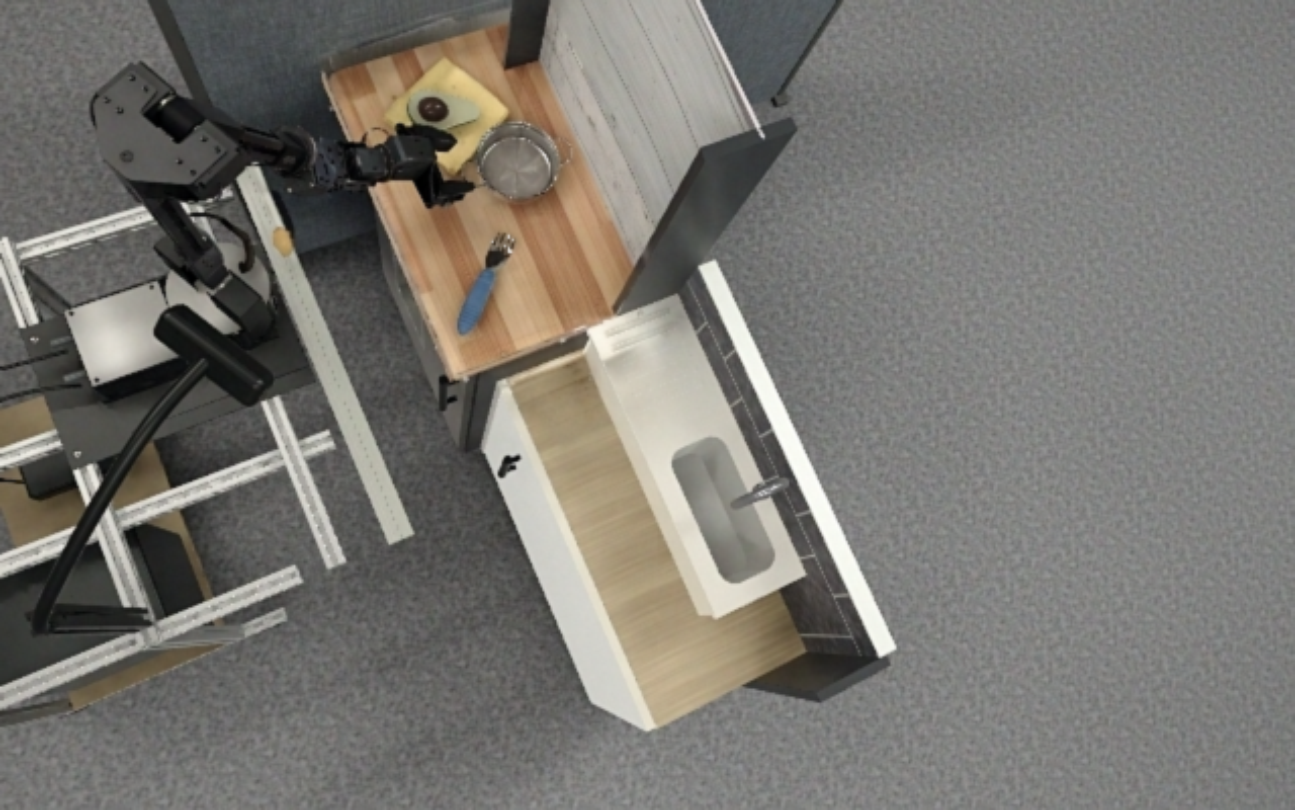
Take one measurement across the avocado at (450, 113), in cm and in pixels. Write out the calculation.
Actual size ~ 7.7 cm
Opposite edges: (409, 103), (475, 119)
Size in the image = sqrt((475 - 409)**2 + (119 - 103)**2) = 68 px
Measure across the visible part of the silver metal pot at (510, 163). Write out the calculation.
Actual size ~ 10.0 cm
Opposite edges: (481, 136), (551, 186)
Size in the image = sqrt((551 - 481)**2 + (186 - 136)**2) = 86 px
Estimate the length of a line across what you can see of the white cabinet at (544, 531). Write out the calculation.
Actual size ~ 45.4 cm
Opposite edges: (494, 415), (626, 720)
Size in the image = sqrt((626 - 494)**2 + (720 - 415)**2) = 332 px
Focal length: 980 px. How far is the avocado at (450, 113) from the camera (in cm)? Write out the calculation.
Depth = focal length * actual size / size in the image = 980 * 7.7 / 68 = 111.0 cm
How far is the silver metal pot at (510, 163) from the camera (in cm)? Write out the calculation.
Depth = focal length * actual size / size in the image = 980 * 10.0 / 86 = 114.0 cm
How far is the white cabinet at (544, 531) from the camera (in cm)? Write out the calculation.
Depth = focal length * actual size / size in the image = 980 * 45.4 / 332 = 134.0 cm
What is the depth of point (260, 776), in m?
1.52
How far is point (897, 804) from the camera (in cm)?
172.2
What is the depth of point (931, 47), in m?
2.08
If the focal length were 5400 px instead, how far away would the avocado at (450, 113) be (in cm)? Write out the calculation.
Depth = focal length * actual size / size in the image = 5400 * 7.7 / 68 = 611.5 cm
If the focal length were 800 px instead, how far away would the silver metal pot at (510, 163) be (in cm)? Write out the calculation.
Depth = focal length * actual size / size in the image = 800 * 10.0 / 86 = 93.0 cm
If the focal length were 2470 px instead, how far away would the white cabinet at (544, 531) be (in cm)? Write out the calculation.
Depth = focal length * actual size / size in the image = 2470 * 45.4 / 332 = 337.8 cm
